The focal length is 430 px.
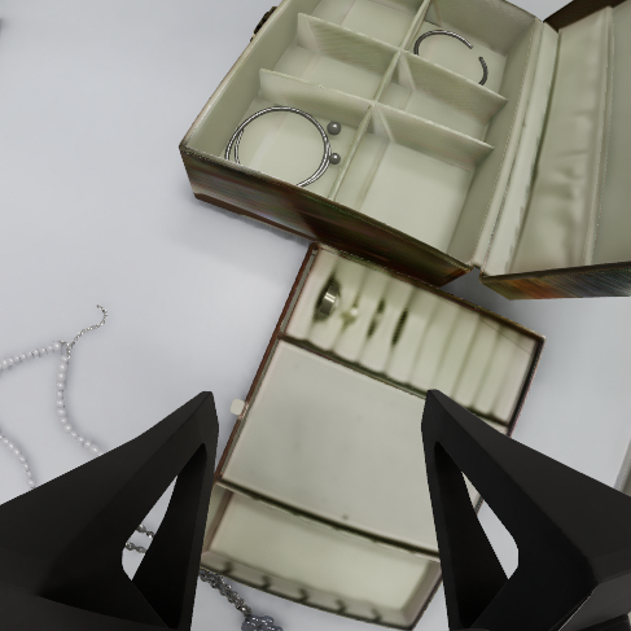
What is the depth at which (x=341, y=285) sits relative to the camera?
0.25m

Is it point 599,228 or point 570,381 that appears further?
point 570,381

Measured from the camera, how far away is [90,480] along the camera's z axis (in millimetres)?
60

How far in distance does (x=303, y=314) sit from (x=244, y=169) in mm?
89

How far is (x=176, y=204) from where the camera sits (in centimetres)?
27.3

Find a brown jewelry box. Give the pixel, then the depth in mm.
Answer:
(599, 106), 185 mm

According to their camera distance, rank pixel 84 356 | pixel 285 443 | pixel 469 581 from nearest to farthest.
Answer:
pixel 469 581, pixel 285 443, pixel 84 356

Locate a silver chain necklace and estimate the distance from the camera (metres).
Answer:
[267, 627], 0.239 metres

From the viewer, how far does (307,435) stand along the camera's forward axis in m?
0.24

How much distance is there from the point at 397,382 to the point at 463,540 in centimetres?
15.7

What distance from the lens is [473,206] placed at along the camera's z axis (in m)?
0.25

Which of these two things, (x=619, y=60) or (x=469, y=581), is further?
(x=619, y=60)

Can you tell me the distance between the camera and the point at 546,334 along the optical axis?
0.28 meters

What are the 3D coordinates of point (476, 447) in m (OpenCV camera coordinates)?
(0.031, 0.026, 0.076)

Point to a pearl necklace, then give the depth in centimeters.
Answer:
(14, 451), 24.1 centimeters

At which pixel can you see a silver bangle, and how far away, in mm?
(329, 158), 272 mm

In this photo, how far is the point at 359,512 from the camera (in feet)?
0.77

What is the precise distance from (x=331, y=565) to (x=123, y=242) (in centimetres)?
25.8

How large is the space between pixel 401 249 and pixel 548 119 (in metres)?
0.14

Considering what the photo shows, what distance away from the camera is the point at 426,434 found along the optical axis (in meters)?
0.11

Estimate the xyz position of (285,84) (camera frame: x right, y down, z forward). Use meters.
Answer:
(-0.019, -0.153, 0.255)
